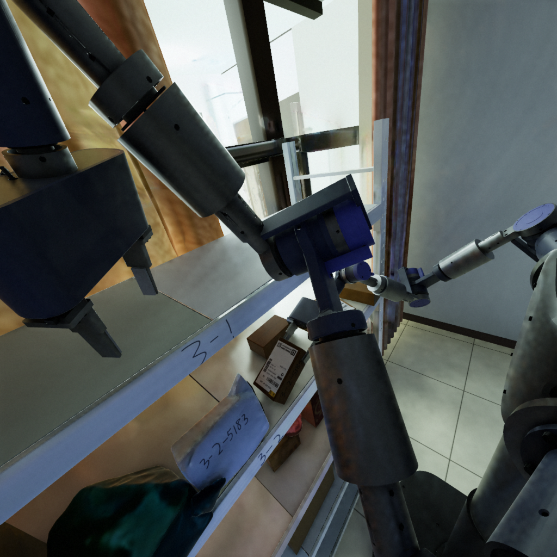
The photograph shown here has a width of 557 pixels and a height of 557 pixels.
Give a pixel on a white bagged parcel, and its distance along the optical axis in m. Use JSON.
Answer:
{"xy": [224, 427], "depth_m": 0.473}

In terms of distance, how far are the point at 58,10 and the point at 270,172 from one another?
1050 mm

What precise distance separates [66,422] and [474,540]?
1037 mm

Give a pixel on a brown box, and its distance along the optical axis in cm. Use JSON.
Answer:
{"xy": [280, 364], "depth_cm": 62.2}

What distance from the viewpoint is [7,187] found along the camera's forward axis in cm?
15.2

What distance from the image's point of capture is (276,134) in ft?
3.582

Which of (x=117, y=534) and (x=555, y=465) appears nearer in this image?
(x=555, y=465)

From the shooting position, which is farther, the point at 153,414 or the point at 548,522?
the point at 153,414

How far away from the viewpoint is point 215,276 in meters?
0.527

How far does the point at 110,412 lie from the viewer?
0.280 metres

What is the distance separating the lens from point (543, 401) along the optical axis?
24.5cm

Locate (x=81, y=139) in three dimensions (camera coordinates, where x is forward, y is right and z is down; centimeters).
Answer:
(49.3, -41.8, -29.6)

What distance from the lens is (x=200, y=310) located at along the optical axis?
40.9cm

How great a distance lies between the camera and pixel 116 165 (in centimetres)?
22.0

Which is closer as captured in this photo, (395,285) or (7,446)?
(7,446)

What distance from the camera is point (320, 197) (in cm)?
27.0

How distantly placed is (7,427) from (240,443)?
375 millimetres

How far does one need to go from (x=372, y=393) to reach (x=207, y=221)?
0.697 meters

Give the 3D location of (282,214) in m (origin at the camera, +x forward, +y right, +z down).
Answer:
(0.295, 0.004, -0.081)
